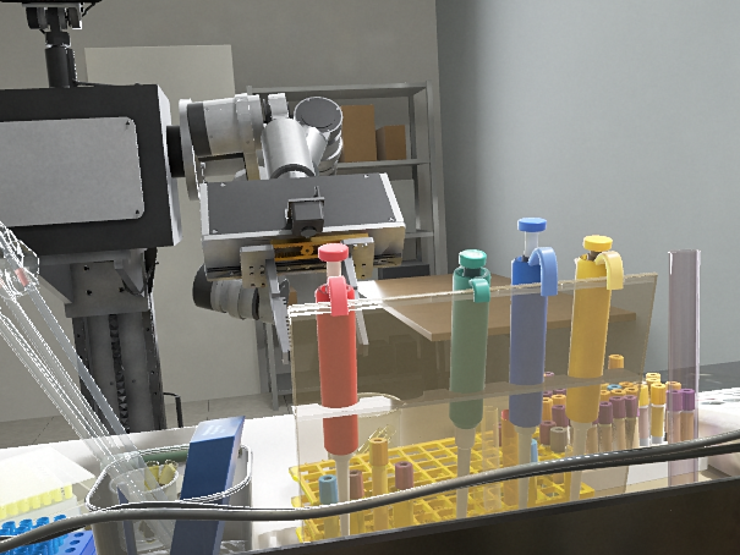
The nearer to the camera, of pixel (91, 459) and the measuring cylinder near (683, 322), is the measuring cylinder near (683, 322).
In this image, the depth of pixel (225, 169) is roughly 109.8 cm.
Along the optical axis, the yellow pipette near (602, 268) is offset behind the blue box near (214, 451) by 7.0 cm.
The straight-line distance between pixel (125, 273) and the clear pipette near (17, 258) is 60.2 cm.
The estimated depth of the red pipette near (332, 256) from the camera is 44.4 cm.
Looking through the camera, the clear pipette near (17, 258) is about 49.3 cm away.
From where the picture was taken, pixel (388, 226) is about 57.1 cm away.
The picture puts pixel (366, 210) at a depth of 58.5 cm.
